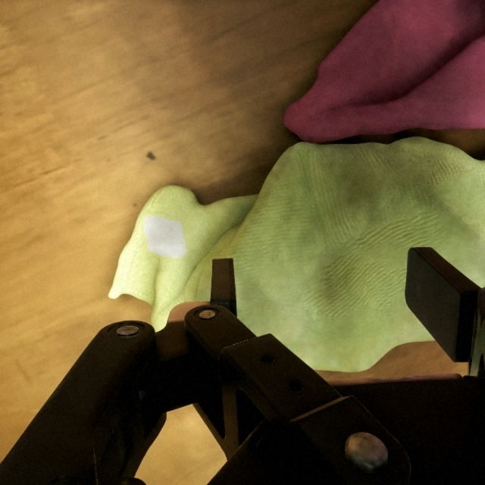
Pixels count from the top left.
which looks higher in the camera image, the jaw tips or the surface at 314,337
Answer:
the jaw tips
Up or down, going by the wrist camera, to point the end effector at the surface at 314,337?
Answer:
down
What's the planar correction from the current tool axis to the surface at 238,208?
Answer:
2.6 cm left; 0.3 cm up
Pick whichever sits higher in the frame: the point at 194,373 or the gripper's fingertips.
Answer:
the gripper's fingertips
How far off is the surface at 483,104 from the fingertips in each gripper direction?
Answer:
7.5 cm right; 5.4 cm up; 4.6 cm forward
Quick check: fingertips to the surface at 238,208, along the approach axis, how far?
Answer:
about 7.3 cm
